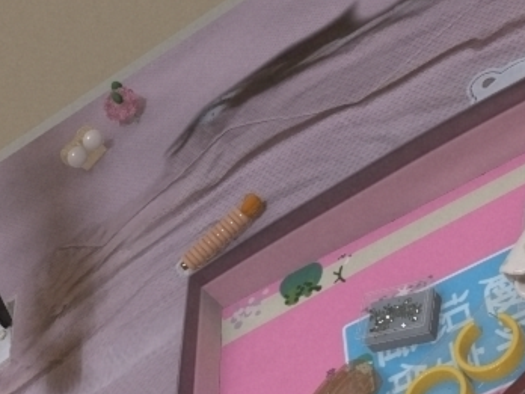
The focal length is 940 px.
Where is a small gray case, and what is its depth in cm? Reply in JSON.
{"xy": [411, 317], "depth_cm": 52.5}
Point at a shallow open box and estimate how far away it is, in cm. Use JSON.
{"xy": [459, 156], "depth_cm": 59.7}
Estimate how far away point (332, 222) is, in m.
0.630
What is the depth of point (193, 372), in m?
0.605
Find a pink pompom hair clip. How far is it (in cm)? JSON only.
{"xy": [127, 109], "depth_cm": 96.8}
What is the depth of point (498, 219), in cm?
56.2
